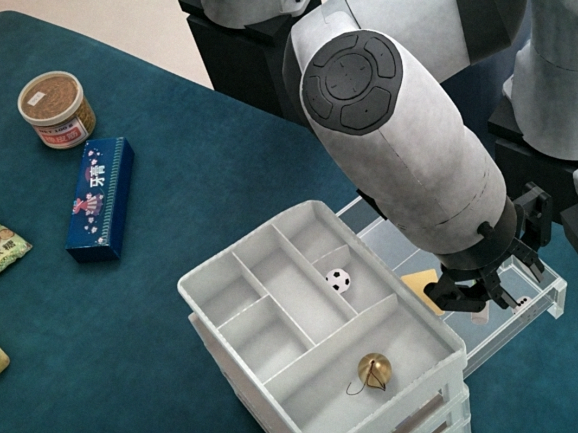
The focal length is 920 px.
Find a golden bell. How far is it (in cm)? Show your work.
Location: (374, 374)
Endpoints: (357, 371), (386, 384)
Apparent size = √((386 − 357)² + (384 − 371)²) = 32 px
Real size ≈ 2.7 cm
Depth = focal length × real size / apparent size = 920 × 2.7 / 32 = 77.6 cm
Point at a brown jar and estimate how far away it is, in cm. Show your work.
Location: (74, 132)
Endpoints: (42, 140), (93, 111)
Apparent size = √((93 − 42)² + (140 − 111)²) = 59 px
Real size ≈ 7.7 cm
Depth = focal length × real size / apparent size = 920 × 7.7 / 59 = 120.1 cm
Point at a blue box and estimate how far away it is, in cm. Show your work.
Location: (100, 238)
Endpoints: (74, 196), (127, 204)
Apparent size = √((127 − 74)² + (204 − 196)²) = 54 px
Real size ≈ 6.5 cm
Depth = focal length × real size / apparent size = 920 × 6.5 / 54 = 110.7 cm
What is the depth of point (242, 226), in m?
1.123
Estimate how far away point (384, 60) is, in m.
0.566
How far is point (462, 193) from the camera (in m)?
0.637
